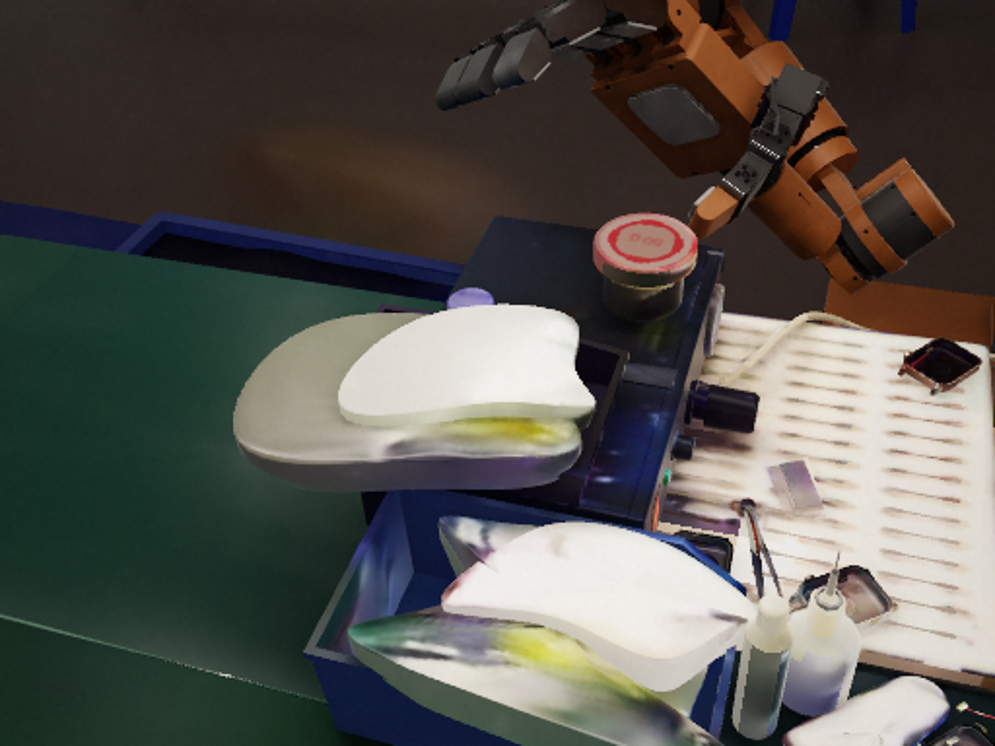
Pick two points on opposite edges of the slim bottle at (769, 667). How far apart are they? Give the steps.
Physical span ≈ 2.2 cm
Endpoints: (740, 662), (786, 671)
Span in the image = √((786 - 740)² + (671 - 662)²) = 47 px
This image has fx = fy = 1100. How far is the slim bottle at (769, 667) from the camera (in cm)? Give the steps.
Depth = focal length · physical span / span in the image = 1100 · 2.2 / 47 = 51.5 cm
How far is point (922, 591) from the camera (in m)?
0.61
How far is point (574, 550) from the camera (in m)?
0.56
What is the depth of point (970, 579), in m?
0.62
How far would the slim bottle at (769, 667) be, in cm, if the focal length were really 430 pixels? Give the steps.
Depth = focal length · physical span / span in the image = 430 · 2.2 / 47 = 20.1 cm
